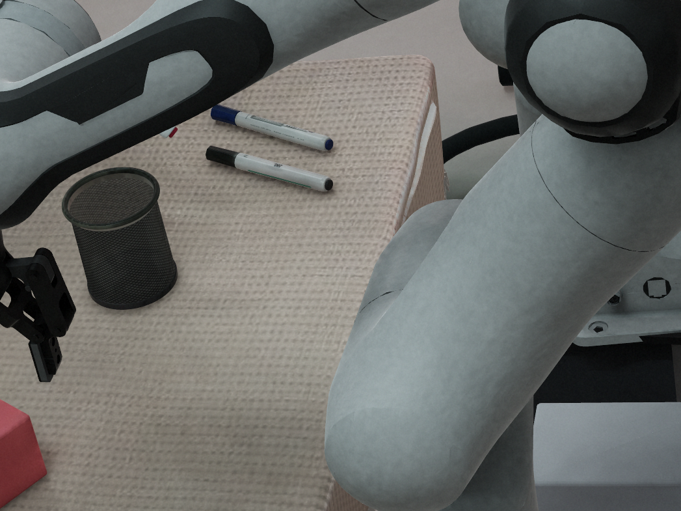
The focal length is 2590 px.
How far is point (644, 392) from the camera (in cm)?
226.4
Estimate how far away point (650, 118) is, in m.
1.44
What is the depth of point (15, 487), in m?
2.19
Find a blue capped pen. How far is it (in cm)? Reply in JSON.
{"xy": [324, 141], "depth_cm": 249.4}
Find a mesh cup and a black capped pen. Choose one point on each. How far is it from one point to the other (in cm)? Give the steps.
Mesh cup: at (112, 217), depth ≈ 239.9 cm
Black capped pen: at (321, 179), depth ≈ 244.4 cm
Gap in the image plane ≈ 19.8 cm
Depth gap = 244.4 - 239.9 = 4.5 cm
Distance = √(gap in the image plane² + depth gap²) = √(19.8² + 4.5²) = 20.3 cm
